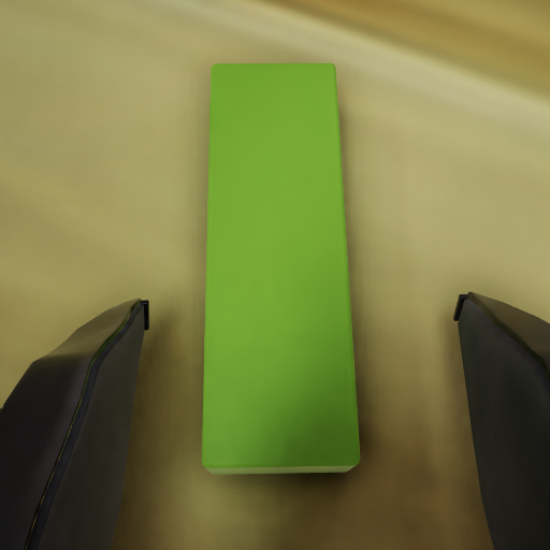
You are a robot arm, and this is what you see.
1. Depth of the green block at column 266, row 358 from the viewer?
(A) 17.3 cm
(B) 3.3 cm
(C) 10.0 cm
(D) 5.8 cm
(C) 10.0 cm
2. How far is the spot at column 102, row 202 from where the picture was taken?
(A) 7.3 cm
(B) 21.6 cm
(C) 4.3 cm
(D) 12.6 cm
(D) 12.6 cm
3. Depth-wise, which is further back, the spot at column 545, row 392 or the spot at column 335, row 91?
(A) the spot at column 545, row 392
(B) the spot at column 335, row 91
(B) the spot at column 335, row 91
